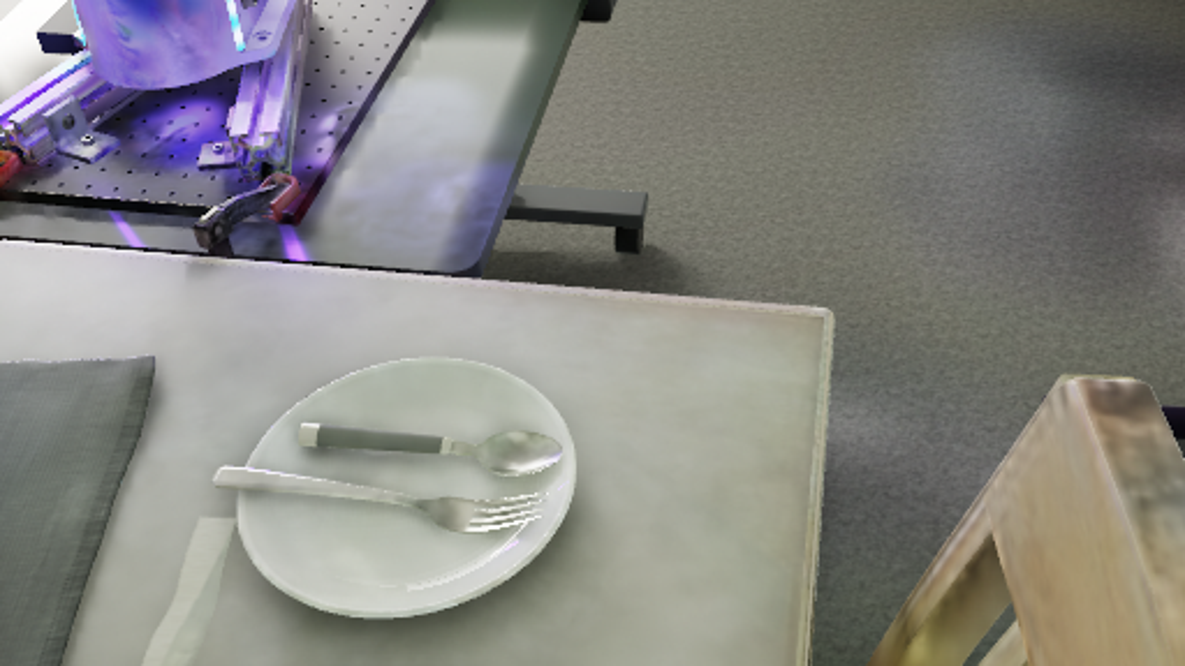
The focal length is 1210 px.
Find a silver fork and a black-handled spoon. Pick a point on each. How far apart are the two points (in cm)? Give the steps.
Silver fork: at (237, 479), depth ~ 71.0 cm
Black-handled spoon: at (510, 454), depth ~ 73.5 cm
Difference in the image plane ~ 15.8 cm
Depth difference = 73.5 - 71.0 = 2.5 cm
Total distance = sqrt(difference in the image plane**2 + depth difference**2) = sqrt(15.8**2 + 2.5**2) = 16.0 cm
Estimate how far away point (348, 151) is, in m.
1.06
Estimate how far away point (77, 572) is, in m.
0.70
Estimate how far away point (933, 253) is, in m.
2.05
